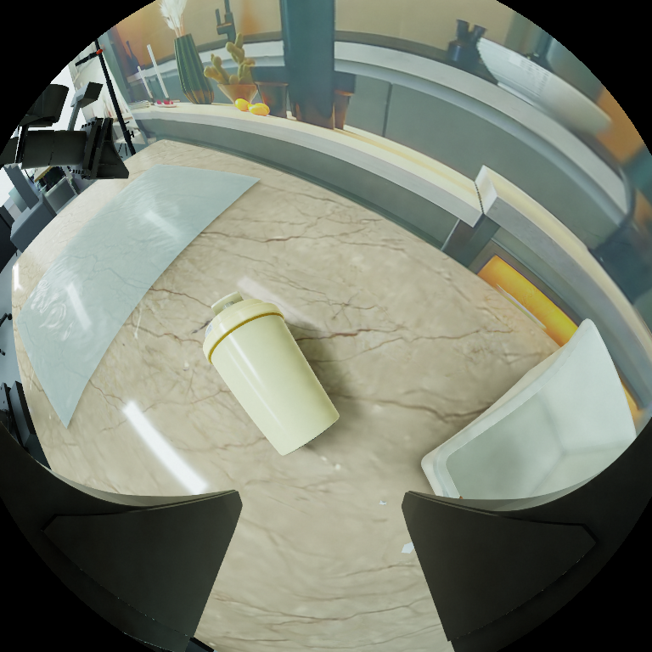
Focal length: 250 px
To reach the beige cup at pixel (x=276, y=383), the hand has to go left.
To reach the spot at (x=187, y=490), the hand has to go left.
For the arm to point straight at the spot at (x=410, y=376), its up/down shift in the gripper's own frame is 1.1 inches down.
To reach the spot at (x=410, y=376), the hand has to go right.
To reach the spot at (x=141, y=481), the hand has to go left.
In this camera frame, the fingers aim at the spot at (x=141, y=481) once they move down.
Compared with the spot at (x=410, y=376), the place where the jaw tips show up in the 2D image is lower.
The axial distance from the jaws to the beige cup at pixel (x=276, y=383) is 4.4 inches.
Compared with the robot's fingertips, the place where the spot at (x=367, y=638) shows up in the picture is lower.
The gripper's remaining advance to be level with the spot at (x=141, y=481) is 3.4 inches.
